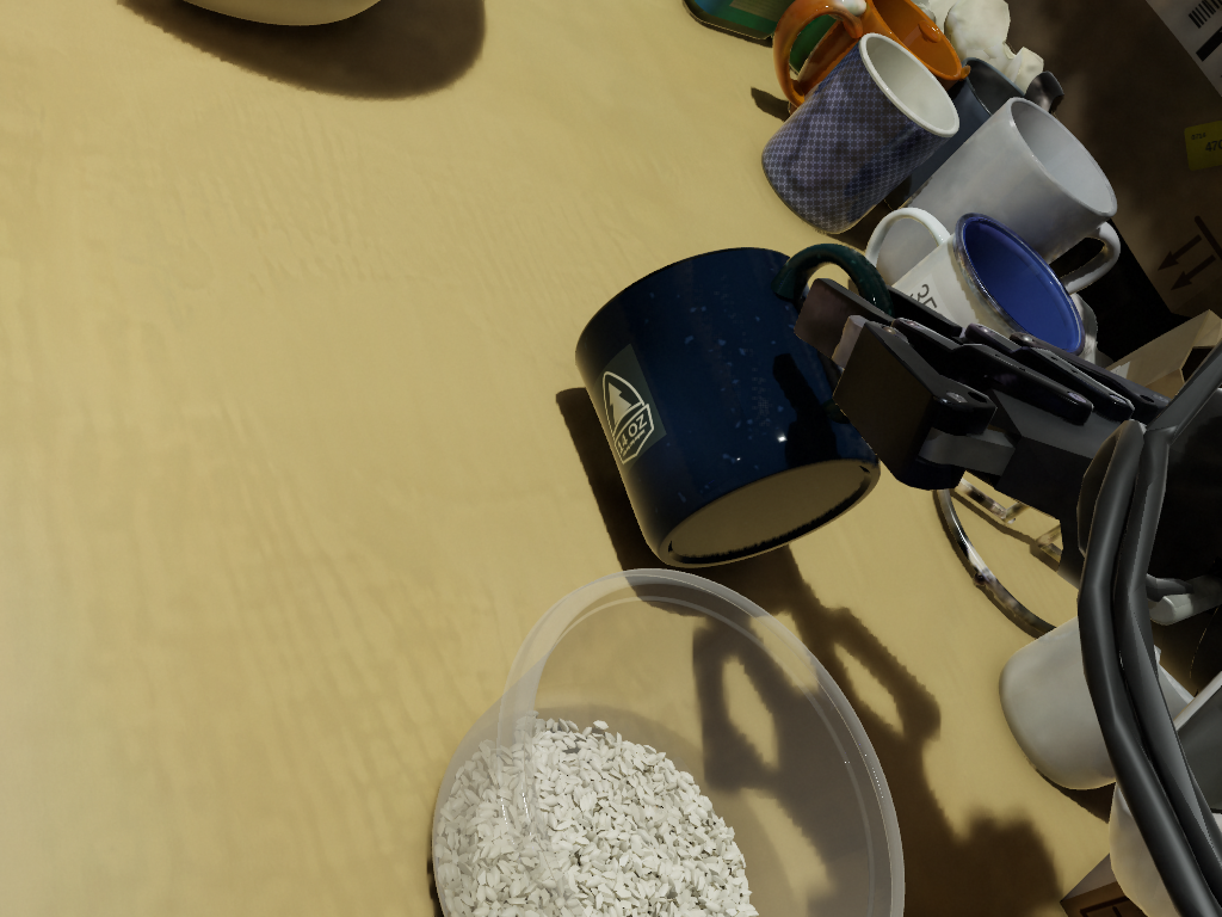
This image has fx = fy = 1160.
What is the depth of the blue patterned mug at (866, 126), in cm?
71.6
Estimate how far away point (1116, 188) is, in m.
0.769
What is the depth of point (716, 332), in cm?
43.0
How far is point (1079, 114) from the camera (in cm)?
79.7
